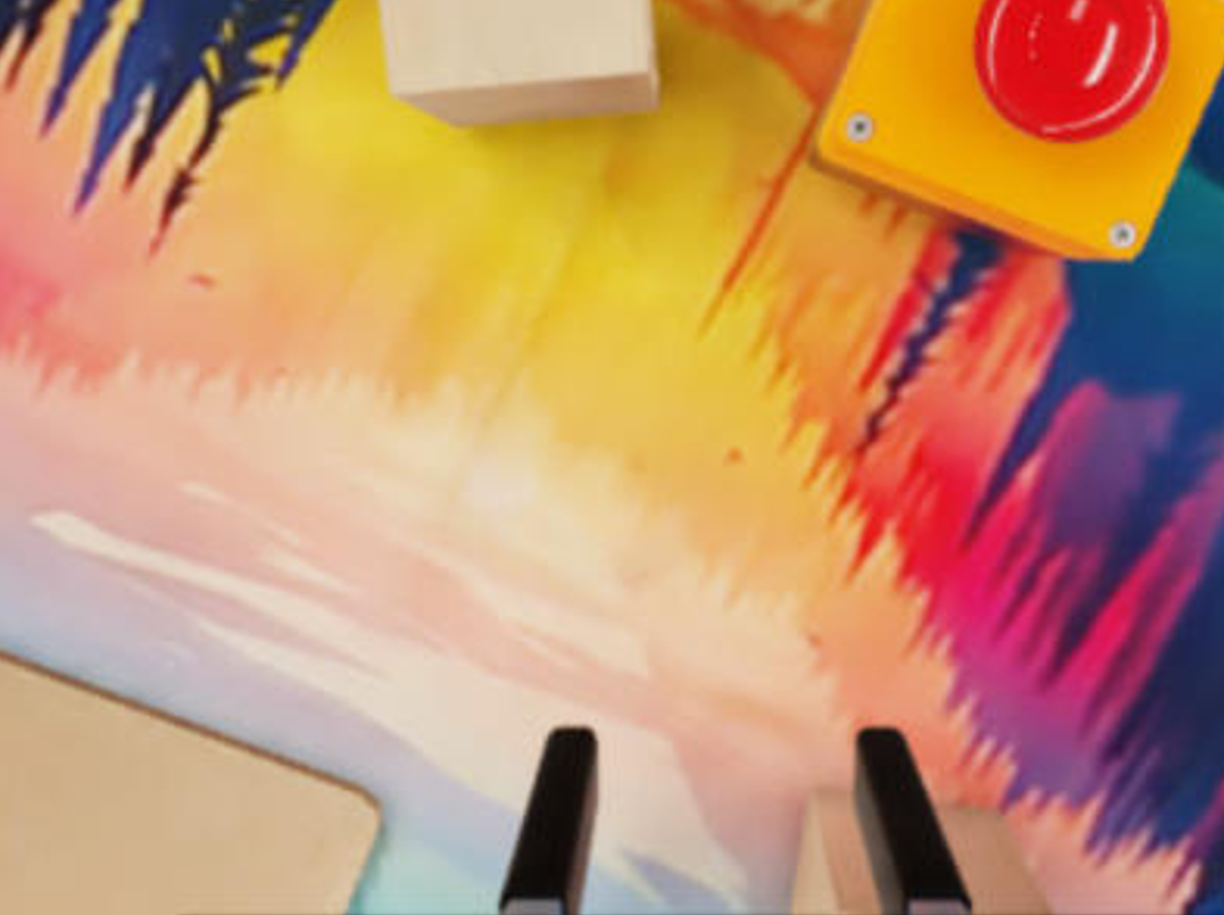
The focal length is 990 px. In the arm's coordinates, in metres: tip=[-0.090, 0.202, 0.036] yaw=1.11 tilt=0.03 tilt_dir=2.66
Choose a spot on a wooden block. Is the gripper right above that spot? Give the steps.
Wooden block: at (478, 42)
Going straight down, the gripper lands at: (715, 588)
Error right in the picture ≈ -0.053 m
Error up in the picture ≈ 0.145 m
Picture right, in the arm's axes = (cos(yaw), sin(yaw)) = (cos(1.11), sin(1.11)) = (0.445, 0.896)
Picture up, in the arm's axes = (-sin(yaw), cos(yaw)) = (-0.896, 0.445)
Move = error right × picture right + error up × picture up = -0.053 × (0.445, 0.896) + 0.145 × (-0.896, 0.445) = (-0.154, 0.017) m
New position = tip + move = (-0.090, 0.202) + (-0.154, 0.017) = (-0.244, 0.219) m
Distance to move = √((-0.154)² + 0.017²) = 0.155 m
Lined up (within 0.02 m)? 0.155 ≥ 0.02, so no
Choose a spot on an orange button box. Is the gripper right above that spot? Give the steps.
Orange button box: at (1007, 129)
Going straight down, the gripper lands at: (715, 588)
Error right in the picture ≈ 0.063 m
Error up in the picture ≈ 0.126 m
Picture right, in the arm's axes = (cos(yaw), sin(yaw)) = (cos(1.11), sin(1.11)) = (0.445, 0.896)
Picture up, in the arm's axes = (-sin(yaw), cos(yaw)) = (-0.896, 0.445)
Move = error right × picture right + error up × picture up = 0.063 × (0.445, 0.896) + 0.126 × (-0.896, 0.445) = (-0.085, 0.113) m
New position = tip + move = (-0.090, 0.202) + (-0.085, 0.113) = (-0.175, 0.315) m
Distance to move = √((-0.085)² + 0.113²) = 0.141 m
Lined up (within 0.02 m)? 0.141 ≥ 0.02, so no
